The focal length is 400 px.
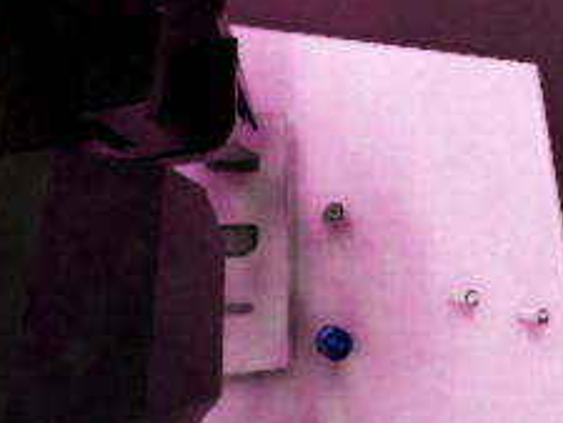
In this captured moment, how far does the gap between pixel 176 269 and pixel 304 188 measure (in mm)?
141

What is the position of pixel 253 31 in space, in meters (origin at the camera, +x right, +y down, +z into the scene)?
(-0.011, -0.095, 0.215)

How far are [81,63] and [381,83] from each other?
16.3cm

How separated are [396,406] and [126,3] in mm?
185

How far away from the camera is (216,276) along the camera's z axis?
73mm

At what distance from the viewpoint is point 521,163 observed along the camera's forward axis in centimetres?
21.1

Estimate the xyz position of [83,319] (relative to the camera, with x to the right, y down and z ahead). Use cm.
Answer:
(-2.2, 1.2, 5.5)

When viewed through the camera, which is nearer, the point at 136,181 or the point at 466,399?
the point at 136,181

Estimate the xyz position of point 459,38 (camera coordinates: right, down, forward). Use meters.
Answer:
(0.115, -0.110, 0.232)

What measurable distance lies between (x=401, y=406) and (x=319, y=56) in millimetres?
181

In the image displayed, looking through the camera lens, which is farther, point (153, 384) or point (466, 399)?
point (466, 399)

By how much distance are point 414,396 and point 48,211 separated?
17.9 cm

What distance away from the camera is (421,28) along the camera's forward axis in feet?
0.758

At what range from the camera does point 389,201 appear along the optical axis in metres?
0.201

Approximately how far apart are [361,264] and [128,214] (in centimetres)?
15.0

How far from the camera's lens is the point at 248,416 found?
0.588 feet

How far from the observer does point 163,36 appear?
8.0cm

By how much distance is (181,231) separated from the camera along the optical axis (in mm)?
65

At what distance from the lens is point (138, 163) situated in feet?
0.205

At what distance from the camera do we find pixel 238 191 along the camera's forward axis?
7.43 inches
